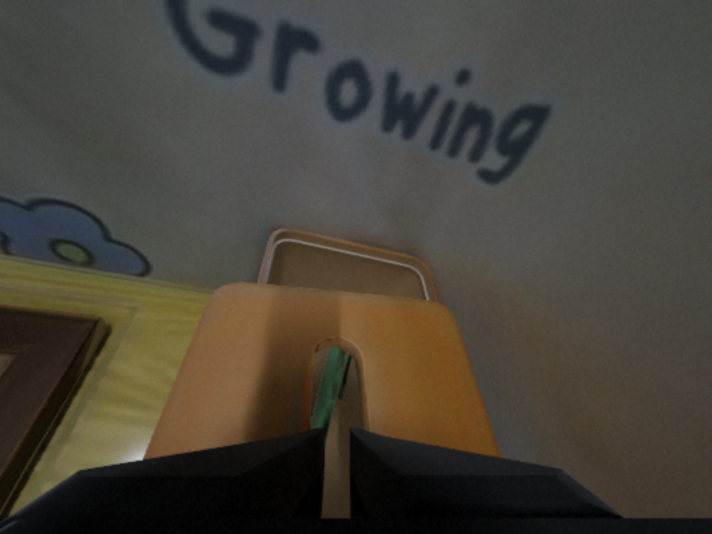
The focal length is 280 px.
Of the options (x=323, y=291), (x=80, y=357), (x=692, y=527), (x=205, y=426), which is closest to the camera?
(x=692, y=527)

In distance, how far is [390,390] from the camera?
0.345 feet

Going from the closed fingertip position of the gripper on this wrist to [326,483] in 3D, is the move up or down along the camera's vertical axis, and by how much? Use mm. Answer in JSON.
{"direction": "down", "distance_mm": 79}

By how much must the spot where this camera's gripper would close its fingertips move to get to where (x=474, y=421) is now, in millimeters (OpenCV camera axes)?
(51, -2, 15)

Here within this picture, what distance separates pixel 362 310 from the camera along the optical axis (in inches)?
5.01

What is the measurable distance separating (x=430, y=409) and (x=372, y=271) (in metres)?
0.13

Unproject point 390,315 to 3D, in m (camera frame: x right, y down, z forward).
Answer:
(0.016, 0.024, 0.129)

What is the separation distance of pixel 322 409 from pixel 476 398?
4.44 inches

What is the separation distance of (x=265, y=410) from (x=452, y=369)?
3.01 inches

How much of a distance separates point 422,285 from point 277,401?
0.14m

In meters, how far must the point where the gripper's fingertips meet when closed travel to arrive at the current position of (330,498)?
0.12

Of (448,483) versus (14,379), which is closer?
(448,483)

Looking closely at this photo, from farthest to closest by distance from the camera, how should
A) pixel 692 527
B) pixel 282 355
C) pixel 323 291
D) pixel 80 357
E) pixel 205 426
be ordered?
1. pixel 80 357
2. pixel 323 291
3. pixel 282 355
4. pixel 205 426
5. pixel 692 527

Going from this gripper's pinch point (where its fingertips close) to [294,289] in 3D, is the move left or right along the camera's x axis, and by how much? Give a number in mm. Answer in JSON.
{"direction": "left", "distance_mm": 22}

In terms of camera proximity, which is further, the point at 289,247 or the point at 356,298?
the point at 289,247

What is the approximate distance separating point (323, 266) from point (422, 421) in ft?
0.44

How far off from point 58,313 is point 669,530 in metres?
0.25

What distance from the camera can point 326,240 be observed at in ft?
0.63

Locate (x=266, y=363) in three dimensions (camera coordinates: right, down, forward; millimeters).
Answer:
(-33, 36, 99)

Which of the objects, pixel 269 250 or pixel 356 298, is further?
pixel 269 250

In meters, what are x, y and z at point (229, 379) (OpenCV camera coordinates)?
(-0.044, 0.039, 0.092)

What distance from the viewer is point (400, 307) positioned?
0.440ft

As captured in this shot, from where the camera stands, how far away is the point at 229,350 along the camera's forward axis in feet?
0.33

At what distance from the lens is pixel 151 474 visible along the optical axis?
1.02 inches

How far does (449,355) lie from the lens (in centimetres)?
12.3

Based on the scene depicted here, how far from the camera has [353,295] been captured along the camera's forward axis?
132mm

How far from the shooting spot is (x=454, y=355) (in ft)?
0.41
